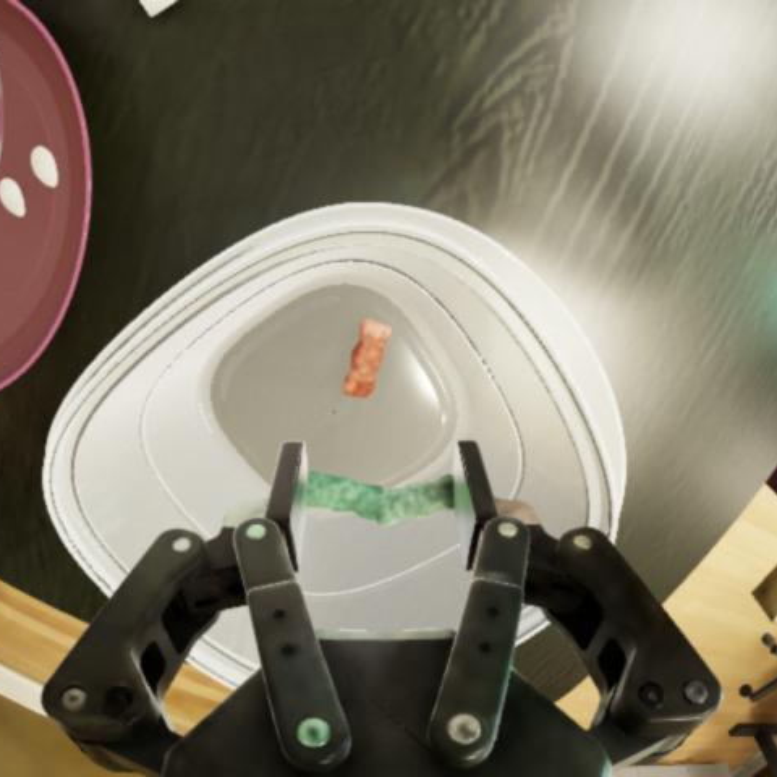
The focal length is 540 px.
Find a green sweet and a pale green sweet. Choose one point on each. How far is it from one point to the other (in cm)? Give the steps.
Green sweet: at (322, 492), depth ≈ 17.0 cm
Pale green sweet: at (420, 507), depth ≈ 17.0 cm
Offset in the image plane ≈ 3.2 cm
Depth offset = 17.0 - 17.0 = 0.0 cm
Total distance = √(offset in the image plane² + depth offset²) = √(3.2² + 0.0²) = 3.2 cm
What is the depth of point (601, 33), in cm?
16.4
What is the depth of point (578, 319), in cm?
21.3
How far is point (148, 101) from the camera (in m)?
0.17
